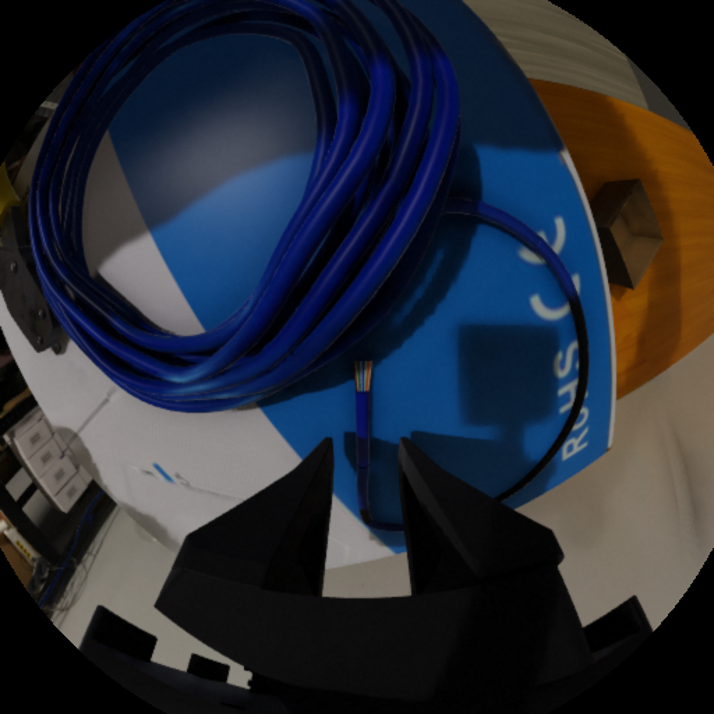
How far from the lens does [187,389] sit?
0.085m

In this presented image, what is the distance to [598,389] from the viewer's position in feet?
0.388

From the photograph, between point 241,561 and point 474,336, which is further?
point 474,336

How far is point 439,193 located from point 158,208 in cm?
11.0

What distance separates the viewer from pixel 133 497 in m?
0.159

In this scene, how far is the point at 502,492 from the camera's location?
144 millimetres

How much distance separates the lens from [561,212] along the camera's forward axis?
0.086 meters

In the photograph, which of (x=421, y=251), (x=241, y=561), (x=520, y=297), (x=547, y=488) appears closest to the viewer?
(x=241, y=561)

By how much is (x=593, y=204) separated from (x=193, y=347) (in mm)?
506

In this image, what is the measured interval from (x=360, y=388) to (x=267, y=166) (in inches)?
3.71

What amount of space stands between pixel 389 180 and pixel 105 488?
0.308m

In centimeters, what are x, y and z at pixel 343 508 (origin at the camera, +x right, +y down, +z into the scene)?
(-0.8, 8.8, 14.5)

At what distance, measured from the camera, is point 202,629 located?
0.076 ft

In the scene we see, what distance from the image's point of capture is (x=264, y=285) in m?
0.067

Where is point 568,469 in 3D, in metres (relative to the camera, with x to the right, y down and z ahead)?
(0.144, 0.076, 0.141)

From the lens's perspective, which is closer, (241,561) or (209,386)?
(241,561)

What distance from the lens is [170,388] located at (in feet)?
0.282
